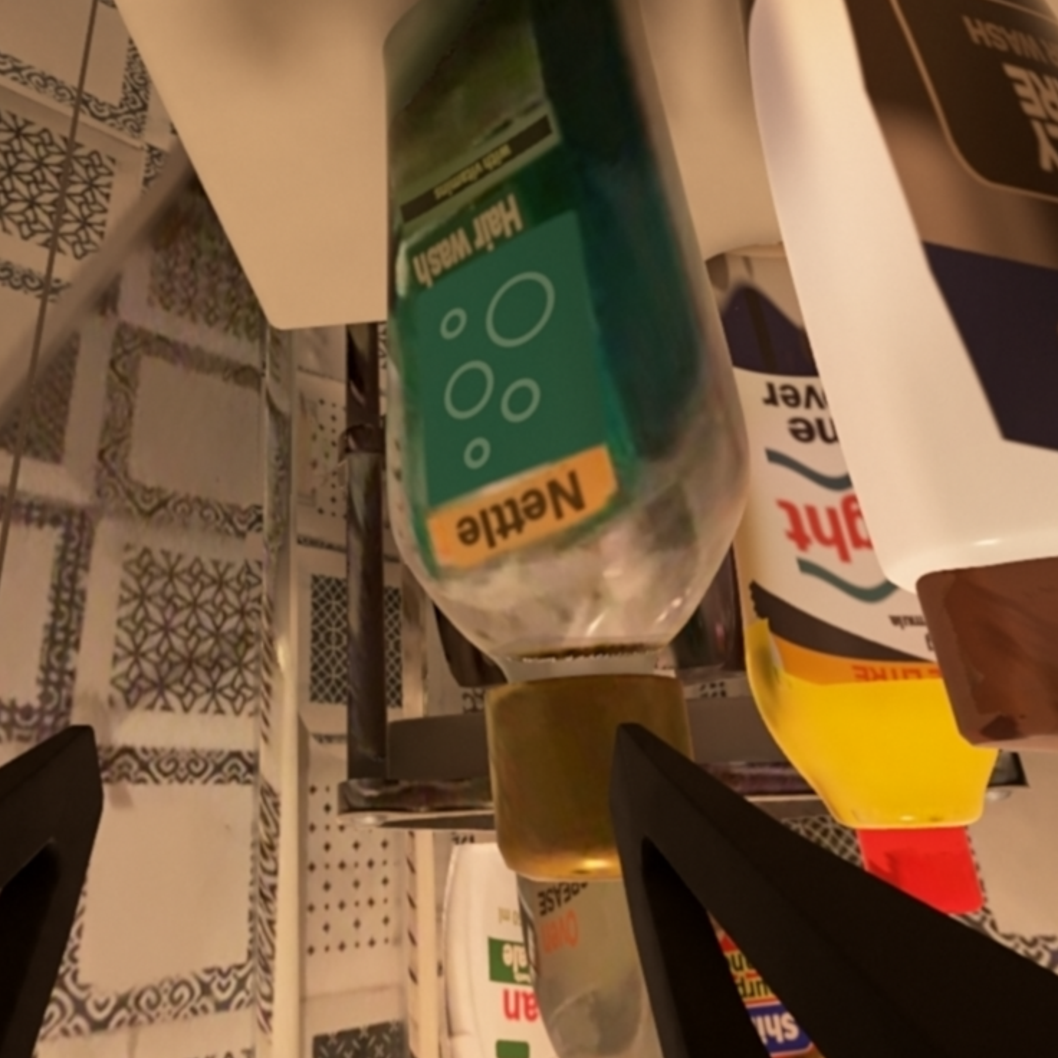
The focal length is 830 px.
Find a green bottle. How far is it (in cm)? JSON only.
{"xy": [505, 223], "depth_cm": 19.5}
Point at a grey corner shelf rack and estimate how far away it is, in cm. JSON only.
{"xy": [453, 749], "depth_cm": 46.7}
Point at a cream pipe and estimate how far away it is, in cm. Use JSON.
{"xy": [424, 860], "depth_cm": 54.7}
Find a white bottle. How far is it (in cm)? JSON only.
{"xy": [1032, 580], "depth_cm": 13.4}
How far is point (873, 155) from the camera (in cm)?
16.5
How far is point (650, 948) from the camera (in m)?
0.10
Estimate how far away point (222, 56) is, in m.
0.26
